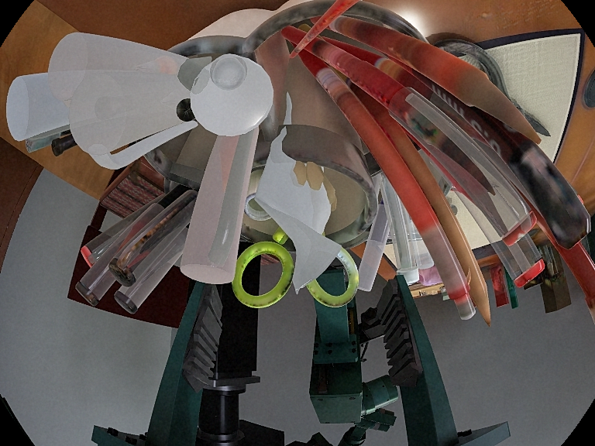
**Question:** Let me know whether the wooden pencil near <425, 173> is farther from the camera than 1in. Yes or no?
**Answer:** Yes.

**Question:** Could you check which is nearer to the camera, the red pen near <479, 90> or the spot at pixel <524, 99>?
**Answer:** The red pen near <479, 90>.

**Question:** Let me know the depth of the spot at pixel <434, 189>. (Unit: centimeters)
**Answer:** About 7.2cm.

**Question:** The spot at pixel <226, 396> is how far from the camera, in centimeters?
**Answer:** About 41.1cm.

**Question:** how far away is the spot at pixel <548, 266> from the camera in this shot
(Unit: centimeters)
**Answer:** About 45.1cm.

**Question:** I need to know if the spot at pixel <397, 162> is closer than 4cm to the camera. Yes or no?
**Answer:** No.

